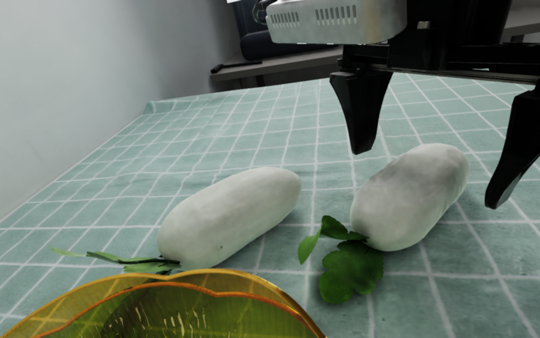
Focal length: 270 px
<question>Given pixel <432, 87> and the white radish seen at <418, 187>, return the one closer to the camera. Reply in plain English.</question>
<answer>Between the white radish seen at <418, 187> and pixel <432, 87>, the nearer to the camera turns out to be the white radish seen at <418, 187>.</answer>
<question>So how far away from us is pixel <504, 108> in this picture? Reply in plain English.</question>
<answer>The depth of pixel <504, 108> is 0.335 m.</answer>
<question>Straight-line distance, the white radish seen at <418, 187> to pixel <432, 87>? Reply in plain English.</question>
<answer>The distance of the white radish seen at <418, 187> from pixel <432, 87> is about 0.325 m.</answer>
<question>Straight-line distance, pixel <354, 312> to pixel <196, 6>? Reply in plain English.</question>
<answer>Measured in 3D, the distance from pixel <354, 312> to pixel <196, 6> is 1.005 m.</answer>
